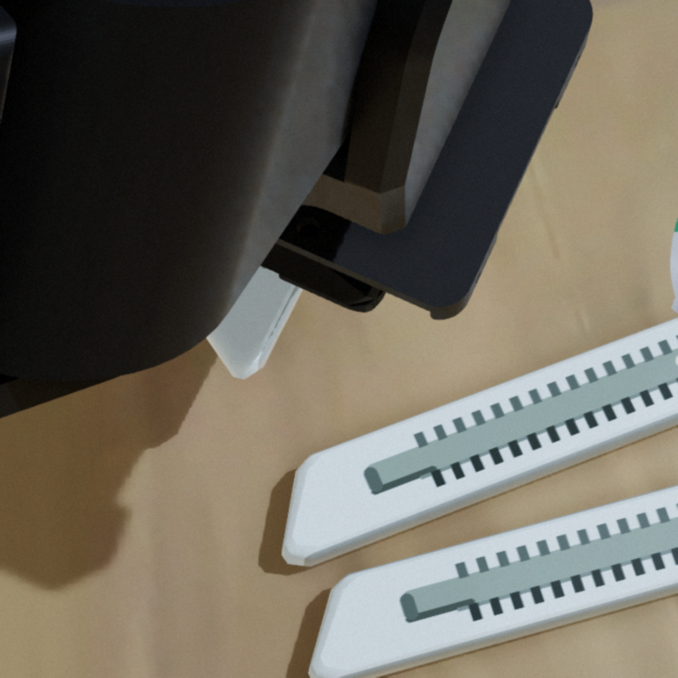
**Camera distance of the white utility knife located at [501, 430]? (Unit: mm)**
481 millimetres

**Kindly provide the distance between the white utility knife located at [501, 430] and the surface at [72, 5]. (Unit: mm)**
274 millimetres

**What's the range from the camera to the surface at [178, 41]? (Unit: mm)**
227 millimetres

